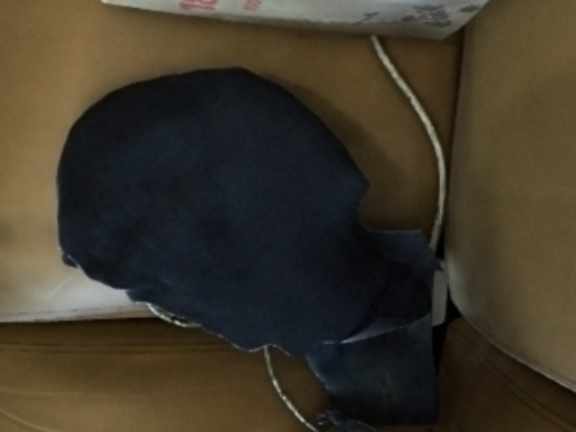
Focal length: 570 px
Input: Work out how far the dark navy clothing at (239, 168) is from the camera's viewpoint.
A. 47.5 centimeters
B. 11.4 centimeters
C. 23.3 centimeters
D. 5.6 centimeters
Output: A.
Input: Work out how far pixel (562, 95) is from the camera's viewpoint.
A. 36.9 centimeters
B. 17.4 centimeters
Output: A.
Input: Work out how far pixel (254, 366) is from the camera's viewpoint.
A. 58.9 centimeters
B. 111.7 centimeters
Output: A.
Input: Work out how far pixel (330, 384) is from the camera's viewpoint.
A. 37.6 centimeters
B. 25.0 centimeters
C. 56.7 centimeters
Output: C.
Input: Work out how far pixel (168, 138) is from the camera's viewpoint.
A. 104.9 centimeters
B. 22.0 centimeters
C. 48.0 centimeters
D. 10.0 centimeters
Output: C.
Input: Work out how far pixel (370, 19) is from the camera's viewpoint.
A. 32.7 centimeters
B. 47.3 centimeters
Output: B.
